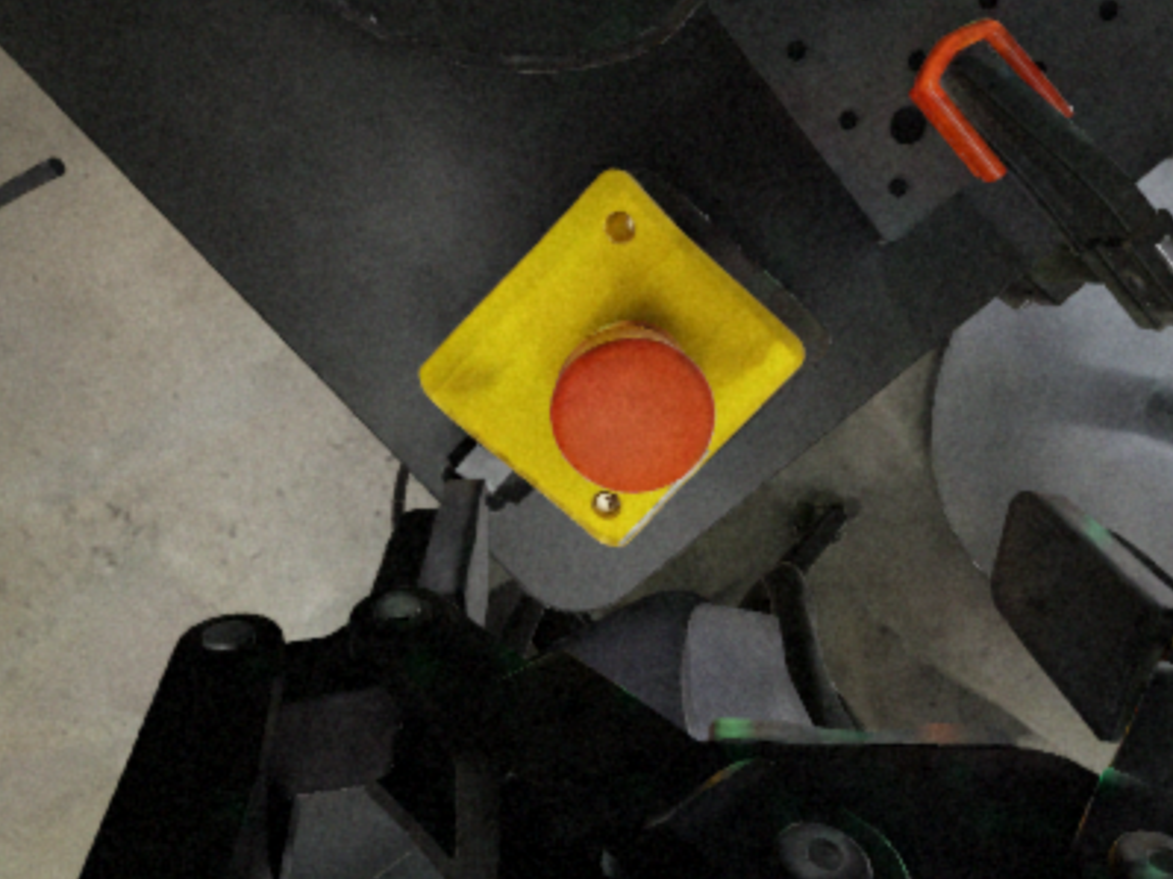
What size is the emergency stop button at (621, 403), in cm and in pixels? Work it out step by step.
Physical span ≈ 4.1 cm
Edge pixels: (570, 352), (690, 472)
Apparent span = √((690 - 570)² + (472 - 352)²) = 170 px
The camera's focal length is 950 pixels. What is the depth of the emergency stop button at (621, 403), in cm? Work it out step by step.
Distance from the camera = focal length × physical span / apparent span = 950 × 4.1 / 170 = 22.9 cm
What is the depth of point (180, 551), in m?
1.169
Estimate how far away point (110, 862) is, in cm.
7.7
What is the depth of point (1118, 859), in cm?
7.0
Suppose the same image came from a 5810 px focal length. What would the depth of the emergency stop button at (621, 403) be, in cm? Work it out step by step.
Distance from the camera = focal length × physical span / apparent span = 5810 × 4.1 / 170 = 140.1 cm
